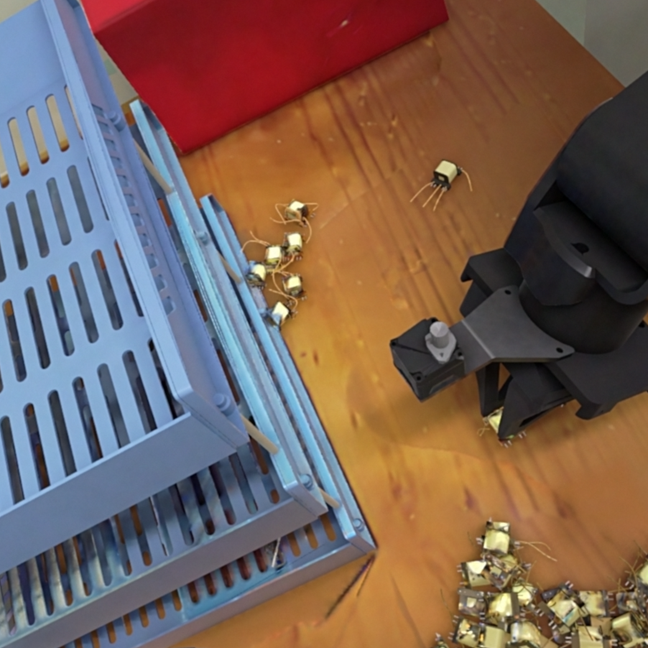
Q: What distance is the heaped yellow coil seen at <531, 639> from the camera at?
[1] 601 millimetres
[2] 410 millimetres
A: 2
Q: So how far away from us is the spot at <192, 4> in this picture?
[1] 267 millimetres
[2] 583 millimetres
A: 2
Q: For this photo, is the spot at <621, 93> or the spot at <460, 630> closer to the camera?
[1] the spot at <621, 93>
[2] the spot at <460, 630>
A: 1
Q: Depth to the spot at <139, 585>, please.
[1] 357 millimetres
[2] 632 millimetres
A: 1
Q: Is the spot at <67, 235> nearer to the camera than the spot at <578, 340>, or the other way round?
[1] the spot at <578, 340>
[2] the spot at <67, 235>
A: 1
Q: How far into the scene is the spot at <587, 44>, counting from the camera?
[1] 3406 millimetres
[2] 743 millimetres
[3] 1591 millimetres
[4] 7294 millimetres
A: 3
